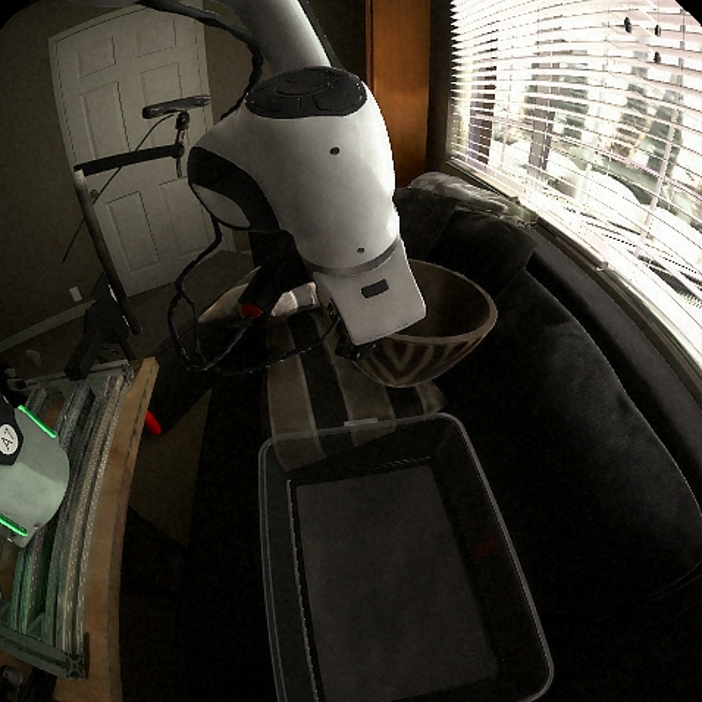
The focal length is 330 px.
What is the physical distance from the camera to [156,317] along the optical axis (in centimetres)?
125.3

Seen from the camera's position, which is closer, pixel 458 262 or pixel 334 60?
pixel 334 60

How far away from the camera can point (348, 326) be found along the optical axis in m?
0.250

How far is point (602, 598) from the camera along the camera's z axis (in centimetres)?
27.3

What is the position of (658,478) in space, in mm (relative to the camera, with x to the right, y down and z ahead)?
(420, 169, 291)

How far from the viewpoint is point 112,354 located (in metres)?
1.089

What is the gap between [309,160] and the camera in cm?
15.8

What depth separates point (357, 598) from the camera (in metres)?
0.488

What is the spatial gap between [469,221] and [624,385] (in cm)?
57.9

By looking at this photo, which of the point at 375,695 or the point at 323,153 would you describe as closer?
the point at 323,153

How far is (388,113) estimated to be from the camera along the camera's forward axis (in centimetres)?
136.5

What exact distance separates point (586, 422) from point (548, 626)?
1.377ft

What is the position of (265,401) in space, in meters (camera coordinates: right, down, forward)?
(-0.190, 0.111, 0.712)

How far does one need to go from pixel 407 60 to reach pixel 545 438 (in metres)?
1.734

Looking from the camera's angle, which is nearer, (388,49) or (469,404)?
(469,404)

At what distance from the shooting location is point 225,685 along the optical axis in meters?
0.345

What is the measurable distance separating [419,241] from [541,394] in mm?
553

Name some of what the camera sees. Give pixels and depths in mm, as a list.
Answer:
- storage box (389, 601): 481 mm
